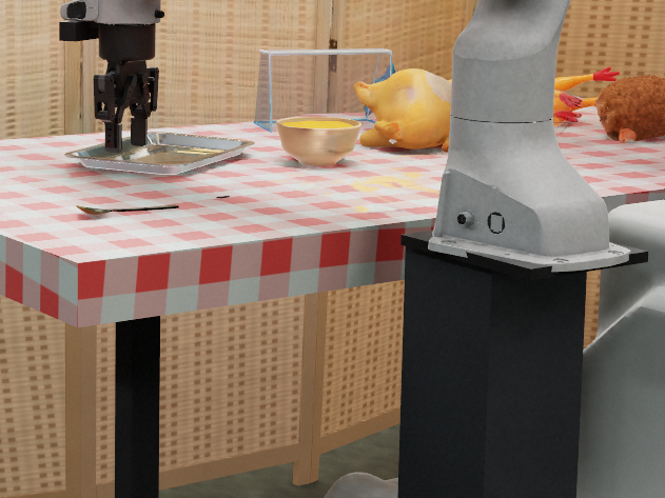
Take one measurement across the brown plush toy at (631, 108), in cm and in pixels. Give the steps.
True size ≈ 9.9 cm
Edges: (627, 76), (636, 140)
Size in pixels = sqrt((636 - 627)^2 + (140 - 76)^2) = 65 px
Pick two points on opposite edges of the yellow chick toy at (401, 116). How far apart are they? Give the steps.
True size ≈ 11.2 cm
Edges: (400, 147), (403, 69)
Size in pixels = sqrt((403 - 400)^2 + (147 - 69)^2) = 78 px
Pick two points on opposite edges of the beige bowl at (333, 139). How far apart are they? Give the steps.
True size ≈ 10.3 cm
Edges: (280, 141), (356, 141)
Size in pixels = 356 - 280 = 76 px
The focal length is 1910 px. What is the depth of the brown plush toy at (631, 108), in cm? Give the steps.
Distance from the camera = focal length * true size / size in pixels = 1910 * 9.9 / 65 = 290.9 cm
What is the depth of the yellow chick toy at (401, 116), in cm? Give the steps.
Distance from the camera = focal length * true size / size in pixels = 1910 * 11.2 / 78 = 274.3 cm
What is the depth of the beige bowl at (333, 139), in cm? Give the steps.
Distance from the camera = focal length * true size / size in pixels = 1910 * 10.3 / 76 = 258.9 cm
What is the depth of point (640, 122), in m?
2.84
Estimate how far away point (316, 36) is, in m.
3.36
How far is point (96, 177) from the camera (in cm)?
252.0
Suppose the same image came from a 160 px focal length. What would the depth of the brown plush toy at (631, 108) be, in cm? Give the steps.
Distance from the camera = focal length * true size / size in pixels = 160 * 9.9 / 65 = 24.4 cm
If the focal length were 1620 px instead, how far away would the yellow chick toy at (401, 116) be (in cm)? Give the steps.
Distance from the camera = focal length * true size / size in pixels = 1620 * 11.2 / 78 = 232.6 cm
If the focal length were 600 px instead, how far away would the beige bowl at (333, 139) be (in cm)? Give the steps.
Distance from the camera = focal length * true size / size in pixels = 600 * 10.3 / 76 = 81.3 cm
